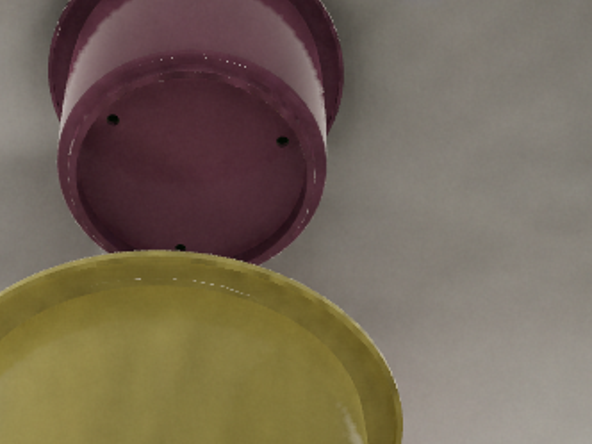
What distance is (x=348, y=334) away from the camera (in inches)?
5.12

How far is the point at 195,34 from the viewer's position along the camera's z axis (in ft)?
0.560

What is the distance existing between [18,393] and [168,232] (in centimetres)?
7.6

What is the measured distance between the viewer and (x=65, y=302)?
123 mm

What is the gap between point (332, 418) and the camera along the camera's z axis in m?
0.120

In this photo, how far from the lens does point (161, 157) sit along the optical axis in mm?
178

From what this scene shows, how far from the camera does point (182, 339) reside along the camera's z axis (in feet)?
0.379

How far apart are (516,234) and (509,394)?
0.177 ft

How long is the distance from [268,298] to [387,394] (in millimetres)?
23

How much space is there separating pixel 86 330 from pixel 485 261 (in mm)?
153

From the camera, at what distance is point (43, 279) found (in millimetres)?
120

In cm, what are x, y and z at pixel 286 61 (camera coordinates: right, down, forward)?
(-0.2, -2.7, 17.7)

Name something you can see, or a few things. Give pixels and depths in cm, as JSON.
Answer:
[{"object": "purple stacking cup", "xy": [246, 50], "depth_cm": 17.1}]

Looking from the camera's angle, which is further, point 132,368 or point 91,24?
point 91,24

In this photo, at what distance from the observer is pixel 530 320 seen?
0.265 metres

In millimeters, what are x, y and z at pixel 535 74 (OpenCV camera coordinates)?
(51, -31, 225)
